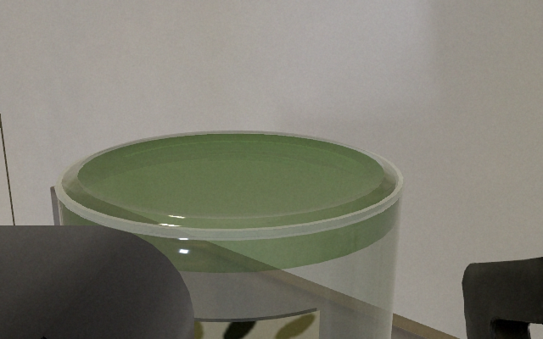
> How far is point 529,267 from me, looking through this camera?
a: 13.0 inches b: 1.6 inches c: 3.2 inches d: 6.5 inches
c
> Which sits in front relative to the camera, point 81,324 or point 314,322?
a: point 314,322 b: point 81,324
b
> Say the depth of point 35,336.
0.7 inches
> How much distance separates the camera from point 120,276?
a: 1.4 inches b: 1.0 inches
b
> Judging from the image, how far is point 35,336 from point 8,258?
0.3 inches
> So how far away from us is point 45,330 in this picture?
a: 0.7 inches b: 2.8 inches c: 5.4 inches d: 1.4 inches
a
> In this picture, how far from the camera is point 8,258?
a: 1.6 inches b: 1.0 inches
b
